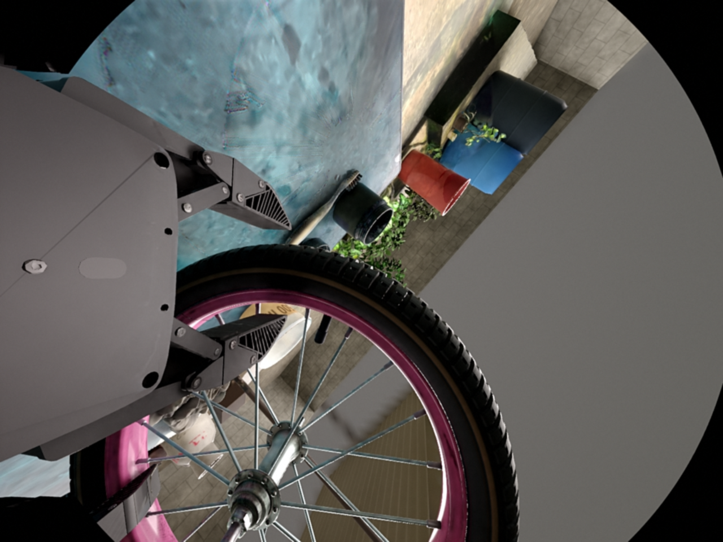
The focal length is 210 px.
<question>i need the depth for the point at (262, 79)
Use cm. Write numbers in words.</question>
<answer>Sixteen centimetres</answer>
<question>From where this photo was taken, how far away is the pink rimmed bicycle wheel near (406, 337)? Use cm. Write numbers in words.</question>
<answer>Sixteen centimetres</answer>
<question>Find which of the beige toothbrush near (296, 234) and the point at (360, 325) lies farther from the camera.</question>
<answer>The beige toothbrush near (296, 234)</answer>
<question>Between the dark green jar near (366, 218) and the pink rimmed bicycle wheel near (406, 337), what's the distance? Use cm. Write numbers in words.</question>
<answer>Twenty-four centimetres</answer>
